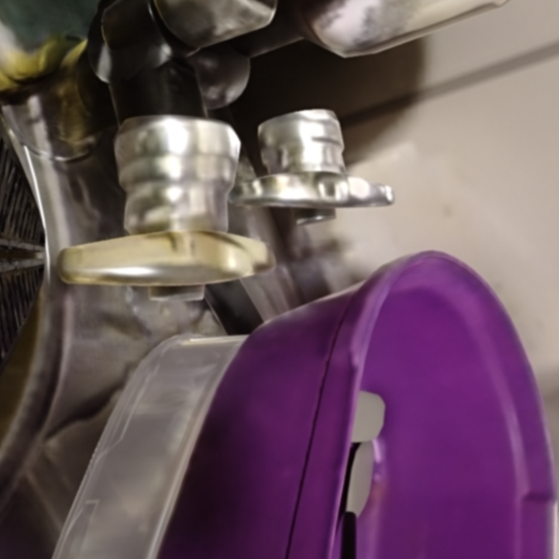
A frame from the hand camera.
Measured from the camera, the metallic tap valve seen at x=152, y=253 is 19.2 cm away.
The distance from the camera to the point at x=71, y=37 exceeds that to the point at x=181, y=544 by 4.1 cm.
As for the point at x=542, y=416 and the point at x=177, y=540, the farther away is the point at x=542, y=416.
In the comparison between the point at x=400, y=449 and the point at x=394, y=195, the closer to the camera is the point at x=394, y=195.
